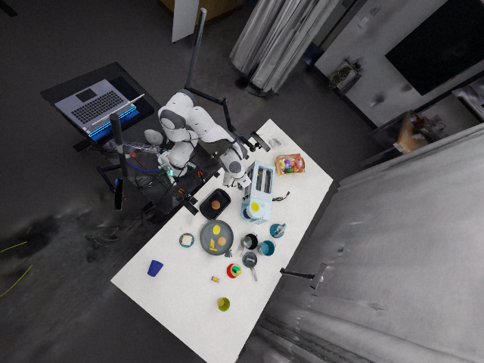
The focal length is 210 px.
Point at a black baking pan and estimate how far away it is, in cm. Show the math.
Location: (223, 196)
Edge pixels: (203, 216), (226, 193)
Size in the image = sqrt((226 - 203)**2 + (216 - 193)**2) = 33 px
Real size ~ 25.6 cm
Depth = focal length * real size / size in the image = 210 * 25.6 / 33 = 162.9 cm
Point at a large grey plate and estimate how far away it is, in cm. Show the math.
Location: (224, 226)
Edge pixels: (216, 219), (216, 255)
Size in the image = 255 - 219 = 36 px
Real size ~ 25.2 cm
Depth = focal length * real size / size in the image = 210 * 25.2 / 36 = 147.0 cm
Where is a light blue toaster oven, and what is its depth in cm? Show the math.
Location: (259, 204)
Edge pixels: (253, 223), (263, 163)
Size in the image = sqrt((263 - 253)**2 + (223 - 163)**2) = 61 px
Real size ~ 47.4 cm
Depth = focal length * real size / size in the image = 210 * 47.4 / 61 = 163.2 cm
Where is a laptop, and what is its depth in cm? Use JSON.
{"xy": [96, 111], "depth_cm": 147.1}
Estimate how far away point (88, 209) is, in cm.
194.8
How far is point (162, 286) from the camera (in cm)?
133.2
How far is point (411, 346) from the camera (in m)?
1.083
